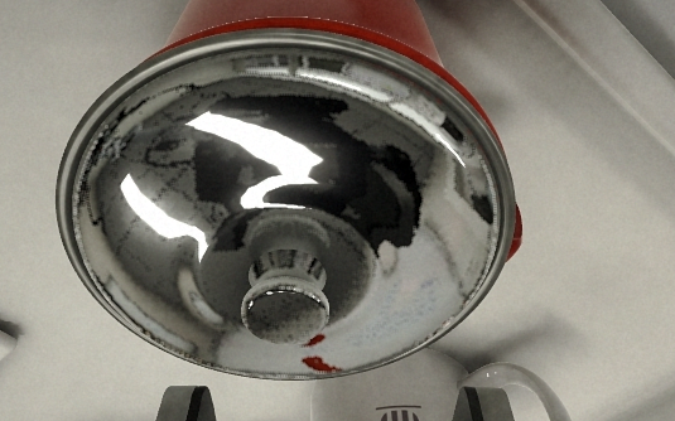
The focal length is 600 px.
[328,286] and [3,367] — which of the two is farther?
[3,367]

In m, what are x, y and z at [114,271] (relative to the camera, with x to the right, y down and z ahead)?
(-0.045, 0.012, 0.122)

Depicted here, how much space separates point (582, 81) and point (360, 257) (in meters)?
0.119

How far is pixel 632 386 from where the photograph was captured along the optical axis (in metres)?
0.308

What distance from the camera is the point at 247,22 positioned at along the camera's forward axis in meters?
0.100

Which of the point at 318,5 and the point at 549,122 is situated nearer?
the point at 318,5

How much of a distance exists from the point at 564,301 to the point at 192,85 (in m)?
0.214

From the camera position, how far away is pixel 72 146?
0.359ft

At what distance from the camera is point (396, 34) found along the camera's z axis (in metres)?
0.123

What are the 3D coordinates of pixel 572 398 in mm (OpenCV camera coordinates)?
(121, 97, 313)

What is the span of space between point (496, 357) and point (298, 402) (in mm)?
101

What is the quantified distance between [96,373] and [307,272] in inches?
8.46

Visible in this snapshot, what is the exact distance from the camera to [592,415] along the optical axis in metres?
0.324

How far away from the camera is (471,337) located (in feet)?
0.909

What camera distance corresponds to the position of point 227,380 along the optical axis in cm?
29.3

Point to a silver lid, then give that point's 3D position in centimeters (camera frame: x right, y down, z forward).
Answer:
(336, 251), at (0.0, 0.8, 11.5)

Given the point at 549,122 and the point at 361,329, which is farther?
the point at 549,122

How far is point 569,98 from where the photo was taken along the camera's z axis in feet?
0.652
